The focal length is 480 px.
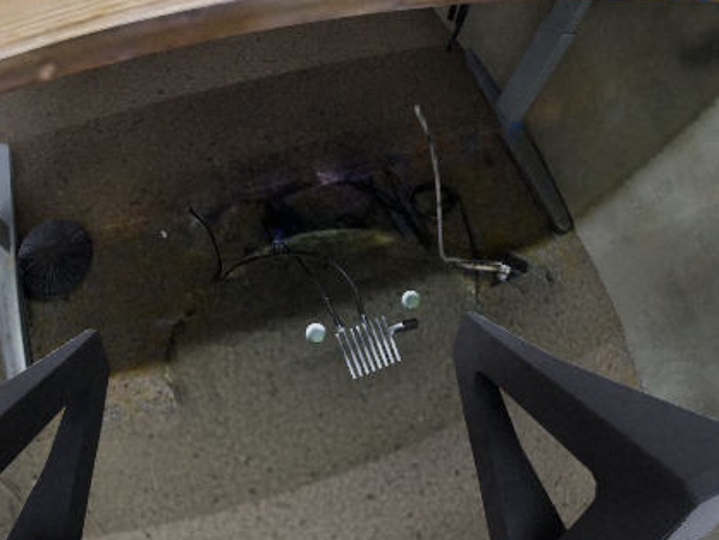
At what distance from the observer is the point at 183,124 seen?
1150 mm

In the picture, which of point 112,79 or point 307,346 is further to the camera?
point 112,79

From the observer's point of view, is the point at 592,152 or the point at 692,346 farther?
the point at 592,152

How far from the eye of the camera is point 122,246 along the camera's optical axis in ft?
3.302

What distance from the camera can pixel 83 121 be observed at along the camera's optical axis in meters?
1.096

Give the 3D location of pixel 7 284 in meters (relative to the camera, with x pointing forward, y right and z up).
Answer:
(0.881, -0.780, -0.059)

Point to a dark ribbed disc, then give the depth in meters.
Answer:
(69,258), 0.914 meters

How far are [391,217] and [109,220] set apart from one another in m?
0.679

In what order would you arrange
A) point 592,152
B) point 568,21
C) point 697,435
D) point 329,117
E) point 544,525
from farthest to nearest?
point 329,117 > point 592,152 > point 568,21 > point 544,525 > point 697,435

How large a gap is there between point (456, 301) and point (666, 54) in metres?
0.728

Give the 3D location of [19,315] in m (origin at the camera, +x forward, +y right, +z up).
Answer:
(0.868, -0.729, -0.125)

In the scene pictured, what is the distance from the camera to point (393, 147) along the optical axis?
1.245 m

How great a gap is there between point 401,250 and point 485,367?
1.042 m

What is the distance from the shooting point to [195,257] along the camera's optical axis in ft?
3.397

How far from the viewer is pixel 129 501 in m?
0.826

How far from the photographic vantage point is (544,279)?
46.91 inches

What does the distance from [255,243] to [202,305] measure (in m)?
0.188

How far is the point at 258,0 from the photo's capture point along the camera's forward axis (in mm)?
200
